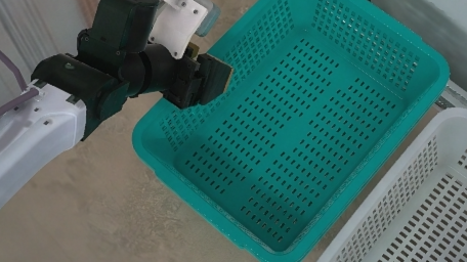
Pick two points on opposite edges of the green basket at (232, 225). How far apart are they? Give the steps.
True span ≈ 35.9 cm
Edges: (199, 213), (375, 6)
Span in the image = sqrt((375 - 199)^2 + (213 - 6)^2) = 272 px
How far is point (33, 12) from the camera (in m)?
1.11
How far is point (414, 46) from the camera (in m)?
1.08
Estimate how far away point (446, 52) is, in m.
1.28
